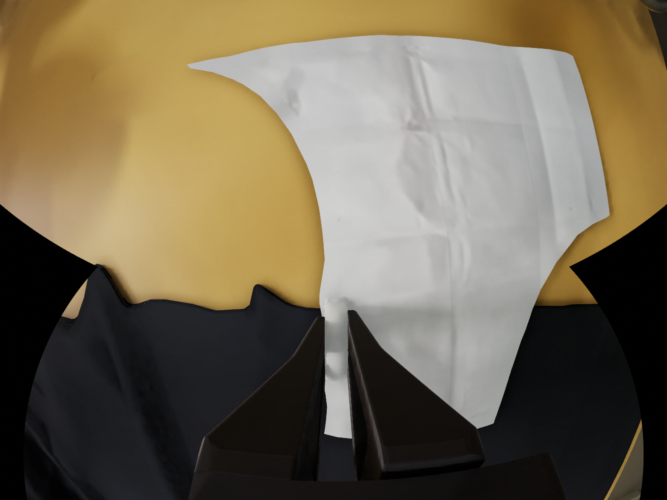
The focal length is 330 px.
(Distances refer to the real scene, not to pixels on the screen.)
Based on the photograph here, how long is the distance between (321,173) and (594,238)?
155 mm

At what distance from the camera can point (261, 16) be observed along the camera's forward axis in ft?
0.453

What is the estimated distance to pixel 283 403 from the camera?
2.68 inches

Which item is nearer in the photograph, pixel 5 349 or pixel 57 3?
pixel 5 349

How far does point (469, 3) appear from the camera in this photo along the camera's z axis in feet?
0.452

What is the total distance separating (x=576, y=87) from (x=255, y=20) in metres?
0.179

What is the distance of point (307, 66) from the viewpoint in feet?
0.450

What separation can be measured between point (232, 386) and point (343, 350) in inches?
2.71

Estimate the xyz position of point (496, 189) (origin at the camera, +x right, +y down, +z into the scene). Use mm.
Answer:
(72, -27, 133)

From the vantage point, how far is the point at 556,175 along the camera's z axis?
0.452 ft

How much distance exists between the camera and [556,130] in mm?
138

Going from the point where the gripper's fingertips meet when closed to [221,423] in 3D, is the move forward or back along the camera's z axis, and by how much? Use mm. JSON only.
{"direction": "back", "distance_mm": 69}

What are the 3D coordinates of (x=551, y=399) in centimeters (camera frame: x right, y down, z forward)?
(12.5, 8.6, 15.0)

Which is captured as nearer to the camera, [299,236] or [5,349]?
[5,349]

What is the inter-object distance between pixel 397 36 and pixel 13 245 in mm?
166

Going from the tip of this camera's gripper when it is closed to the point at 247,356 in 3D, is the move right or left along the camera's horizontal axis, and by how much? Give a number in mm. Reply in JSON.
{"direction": "left", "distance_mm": 41}

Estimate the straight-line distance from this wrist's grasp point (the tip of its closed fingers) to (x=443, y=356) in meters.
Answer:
0.047

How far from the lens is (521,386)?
14.9 centimetres

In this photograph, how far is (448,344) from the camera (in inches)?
5.04

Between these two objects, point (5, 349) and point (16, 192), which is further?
point (16, 192)

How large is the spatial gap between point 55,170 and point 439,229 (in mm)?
207

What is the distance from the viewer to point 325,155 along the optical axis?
135 millimetres

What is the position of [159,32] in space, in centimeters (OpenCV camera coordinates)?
(-9.5, -11.9, 13.8)

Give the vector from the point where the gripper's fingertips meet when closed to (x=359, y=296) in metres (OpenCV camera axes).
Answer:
(0.009, -0.011, 0.000)
